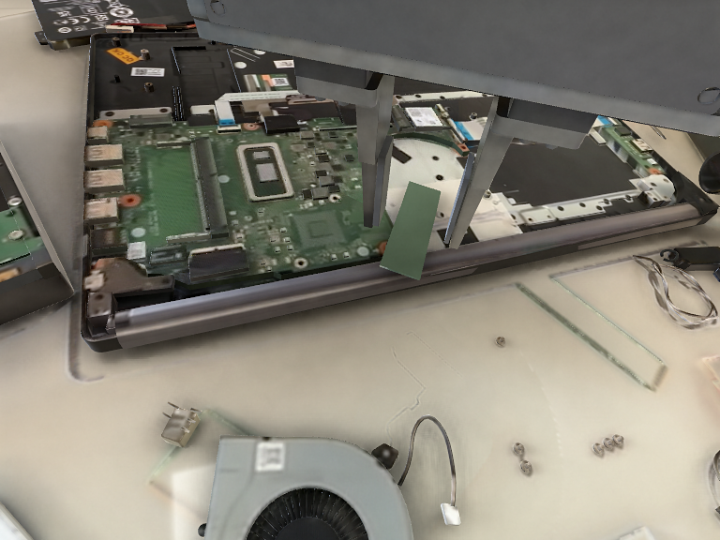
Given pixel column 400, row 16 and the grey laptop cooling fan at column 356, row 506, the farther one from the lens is the grey laptop cooling fan at column 356, row 506.
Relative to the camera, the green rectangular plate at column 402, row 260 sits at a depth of 0.204 m.
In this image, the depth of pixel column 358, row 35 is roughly 0.117 m.
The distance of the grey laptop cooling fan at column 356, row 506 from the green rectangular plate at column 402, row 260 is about 0.105 m.
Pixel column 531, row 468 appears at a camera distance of 0.177 m.
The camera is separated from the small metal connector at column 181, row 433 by 0.159 m.
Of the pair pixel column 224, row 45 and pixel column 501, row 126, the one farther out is pixel column 224, row 45.
